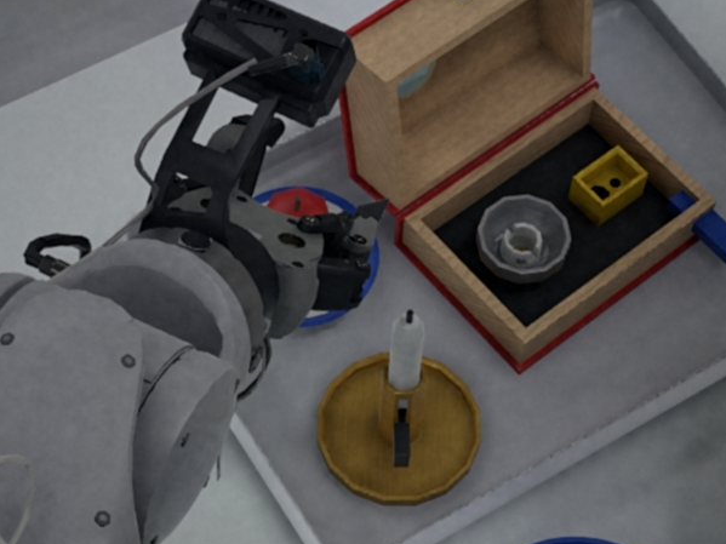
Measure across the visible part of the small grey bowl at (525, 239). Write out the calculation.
Physical size ≈ 5.5 cm
Edges: (479, 224), (567, 253)
Size in the image = √((567 - 479)² + (253 - 224)²) = 93 px
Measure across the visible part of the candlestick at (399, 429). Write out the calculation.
Physical size ≈ 9.4 cm
Edges: (317, 429), (481, 429)
Size in the image = 481 - 317 = 164 px
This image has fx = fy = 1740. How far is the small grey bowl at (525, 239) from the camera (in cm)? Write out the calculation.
Depth = focal length × physical size / size in the image = 1740 × 5.5 / 93 = 102.9 cm
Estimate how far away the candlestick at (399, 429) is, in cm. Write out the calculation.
Depth = focal length × physical size / size in the image = 1740 × 9.4 / 164 = 99.7 cm
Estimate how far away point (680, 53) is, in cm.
112.8
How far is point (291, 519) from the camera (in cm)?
97.5
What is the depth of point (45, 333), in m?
0.60
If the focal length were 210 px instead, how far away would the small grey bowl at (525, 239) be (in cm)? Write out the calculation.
Depth = focal length × physical size / size in the image = 210 × 5.5 / 93 = 12.4 cm
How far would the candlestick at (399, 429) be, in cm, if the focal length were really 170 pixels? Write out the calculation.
Depth = focal length × physical size / size in the image = 170 × 9.4 / 164 = 9.7 cm
